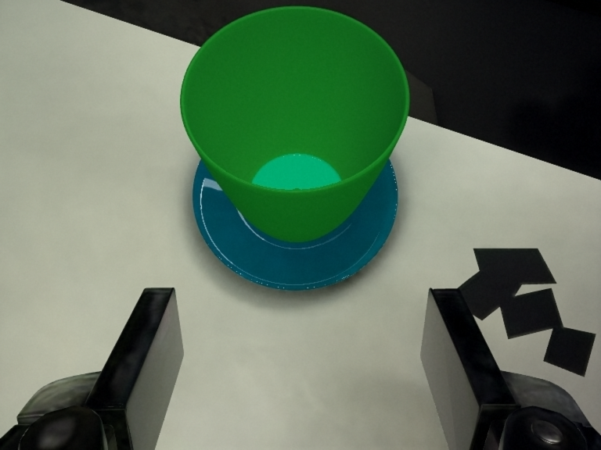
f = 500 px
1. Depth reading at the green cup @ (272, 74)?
Approximately 20.9cm.
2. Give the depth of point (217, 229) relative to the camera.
About 23.5cm from the camera.
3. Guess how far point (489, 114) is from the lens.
Its depth is about 117.7cm.
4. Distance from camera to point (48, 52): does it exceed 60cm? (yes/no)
No
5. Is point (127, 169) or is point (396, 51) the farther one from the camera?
Point (396, 51) is farther.
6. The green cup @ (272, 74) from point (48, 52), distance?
Just about 15.3cm.
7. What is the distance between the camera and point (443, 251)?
Somewhere near 23.9cm.
